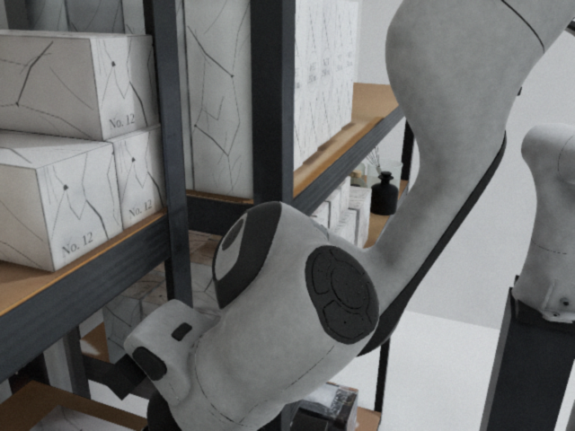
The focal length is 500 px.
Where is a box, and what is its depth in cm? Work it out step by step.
Pixel: (43, 64)
Opposite edges: (77, 138), (81, 32)
Size in pixels = √((81 − 77)² + (138 − 32)²) = 106 px
Real size ≈ 9.3 cm
Distance = focal length × real size ÷ size in pixels = 500 × 9.3 ÷ 106 = 43.9 cm
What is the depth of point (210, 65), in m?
0.591
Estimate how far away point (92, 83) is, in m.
0.418
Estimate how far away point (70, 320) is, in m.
0.407
